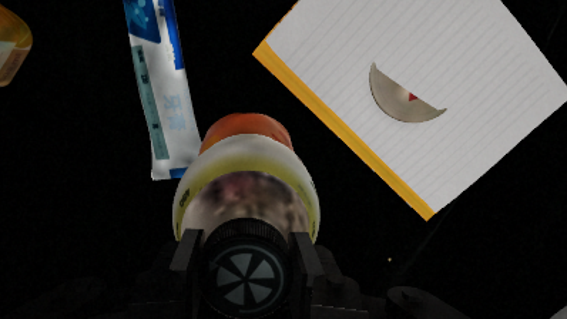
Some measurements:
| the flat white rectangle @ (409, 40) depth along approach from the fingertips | 21 centimetres. |
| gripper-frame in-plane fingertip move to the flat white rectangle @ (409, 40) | Right by 12 centimetres, then up by 9 centimetres. |
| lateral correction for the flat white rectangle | Right. |
